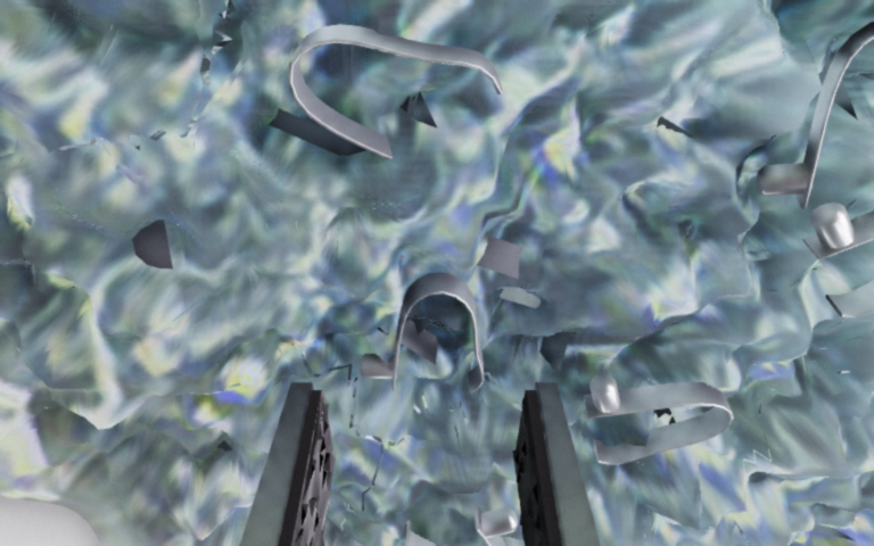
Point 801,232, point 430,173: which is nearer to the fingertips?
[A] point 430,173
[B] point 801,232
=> A
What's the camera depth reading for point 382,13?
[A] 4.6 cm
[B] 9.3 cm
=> B
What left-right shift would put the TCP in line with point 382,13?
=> left by 0.6 cm
